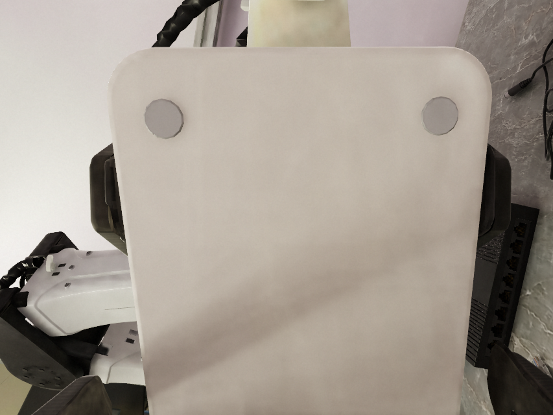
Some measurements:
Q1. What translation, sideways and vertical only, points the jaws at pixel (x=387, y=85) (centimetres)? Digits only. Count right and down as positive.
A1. +1.6, -6.7

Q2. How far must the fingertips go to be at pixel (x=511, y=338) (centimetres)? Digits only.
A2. 30.1

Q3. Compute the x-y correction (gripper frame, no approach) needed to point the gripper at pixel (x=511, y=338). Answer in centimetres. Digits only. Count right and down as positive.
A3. +17.5, +17.7

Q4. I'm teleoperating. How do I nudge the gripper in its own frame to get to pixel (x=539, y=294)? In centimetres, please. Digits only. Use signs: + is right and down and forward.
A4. +18.6, +13.0, +17.0

